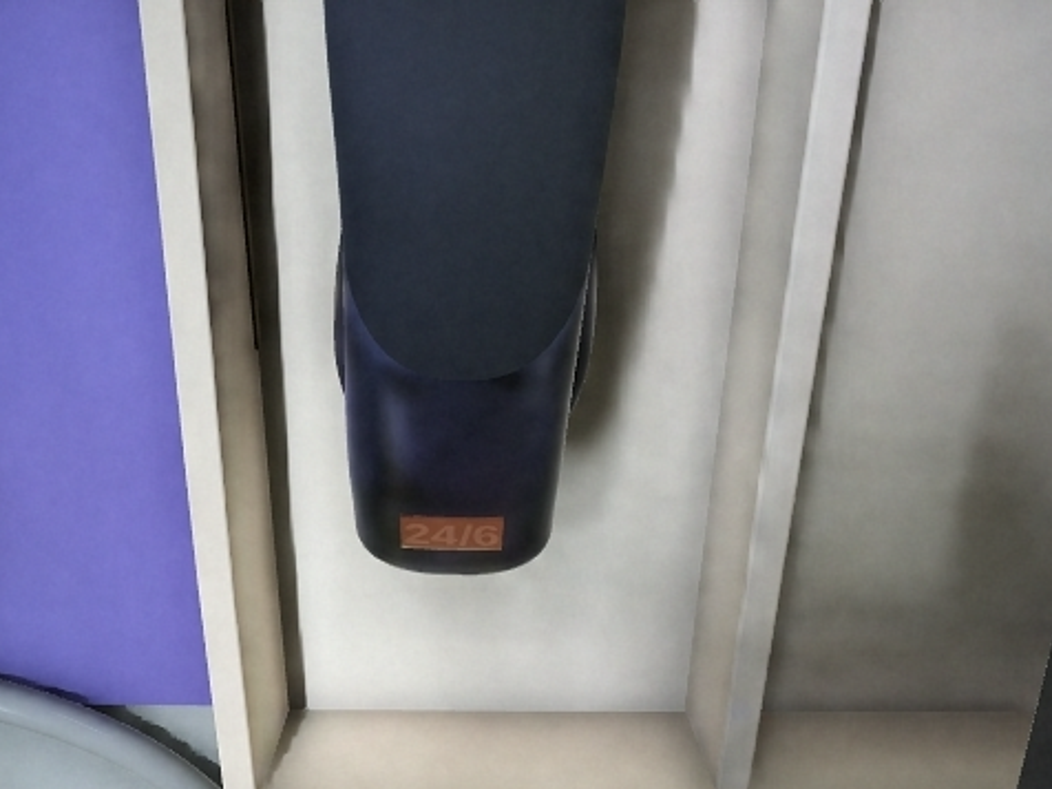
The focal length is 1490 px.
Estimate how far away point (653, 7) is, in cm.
22.0
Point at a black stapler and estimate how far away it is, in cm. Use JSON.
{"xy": [440, 392], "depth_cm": 19.0}
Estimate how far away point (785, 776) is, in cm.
28.3
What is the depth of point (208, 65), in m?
0.209
